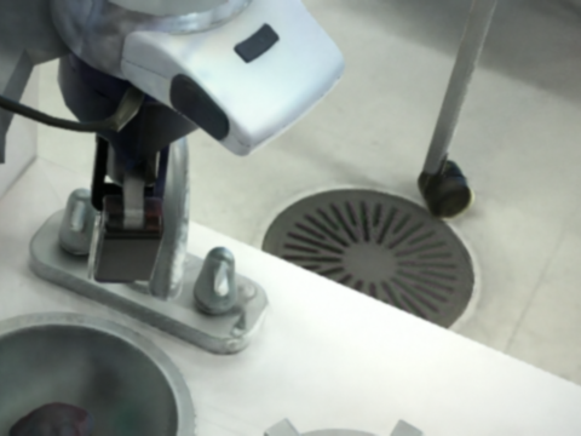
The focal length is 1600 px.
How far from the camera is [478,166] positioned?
1.83m

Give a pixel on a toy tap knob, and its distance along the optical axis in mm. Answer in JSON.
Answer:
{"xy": [220, 264], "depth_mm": 974}

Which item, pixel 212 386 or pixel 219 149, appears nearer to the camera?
pixel 212 386

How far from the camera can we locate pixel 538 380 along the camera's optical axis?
1015mm

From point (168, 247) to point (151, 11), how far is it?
0.26 m

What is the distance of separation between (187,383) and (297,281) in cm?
11.7

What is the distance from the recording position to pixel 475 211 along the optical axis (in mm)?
1780

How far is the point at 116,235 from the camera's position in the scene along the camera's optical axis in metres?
0.73

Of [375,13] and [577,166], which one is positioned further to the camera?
[375,13]

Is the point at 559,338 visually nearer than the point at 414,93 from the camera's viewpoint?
Yes

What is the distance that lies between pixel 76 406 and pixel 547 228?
903 mm

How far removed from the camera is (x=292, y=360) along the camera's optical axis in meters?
1.00

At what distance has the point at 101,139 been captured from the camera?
75.5 cm

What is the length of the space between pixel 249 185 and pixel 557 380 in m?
0.79

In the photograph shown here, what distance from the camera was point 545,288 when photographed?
1.71m

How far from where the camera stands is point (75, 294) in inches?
39.95

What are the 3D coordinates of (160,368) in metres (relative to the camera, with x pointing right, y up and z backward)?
(-0.079, -0.092, -0.978)

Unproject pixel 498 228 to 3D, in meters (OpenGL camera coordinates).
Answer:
(0.228, -0.011, -1.765)
